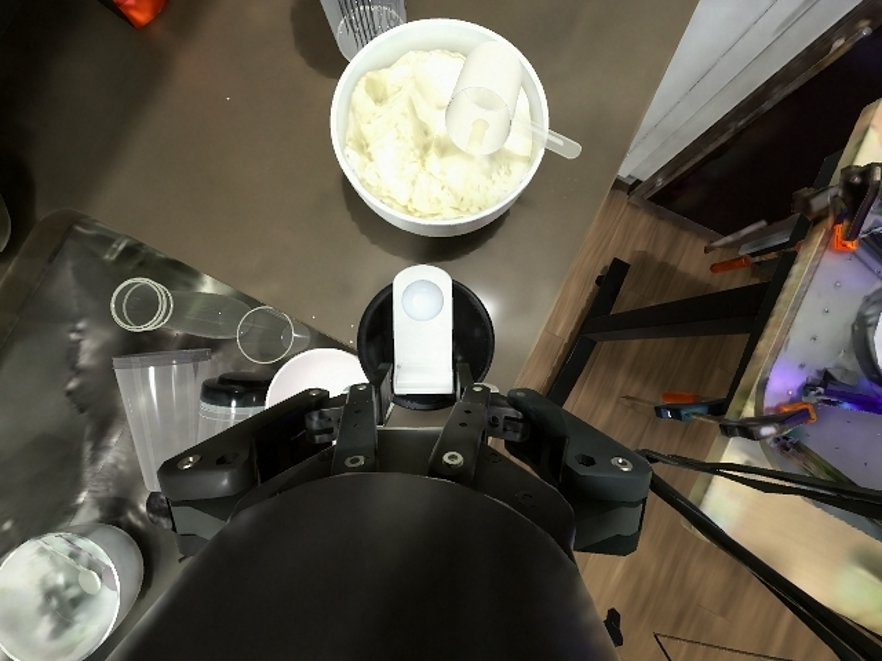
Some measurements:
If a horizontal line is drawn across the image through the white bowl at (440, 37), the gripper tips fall below it.
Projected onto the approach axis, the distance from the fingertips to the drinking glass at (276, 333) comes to 27 centimetres.
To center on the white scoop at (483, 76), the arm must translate right.
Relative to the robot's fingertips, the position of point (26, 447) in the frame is lower.
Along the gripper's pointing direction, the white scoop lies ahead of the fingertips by 4 centimetres.
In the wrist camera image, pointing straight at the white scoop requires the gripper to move up.
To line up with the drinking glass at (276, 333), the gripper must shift left.
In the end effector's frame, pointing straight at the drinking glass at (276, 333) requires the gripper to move down.
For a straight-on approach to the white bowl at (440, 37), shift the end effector 1 centimetre to the right and 25 centimetres up.
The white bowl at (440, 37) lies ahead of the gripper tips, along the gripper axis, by 11 centimetres.
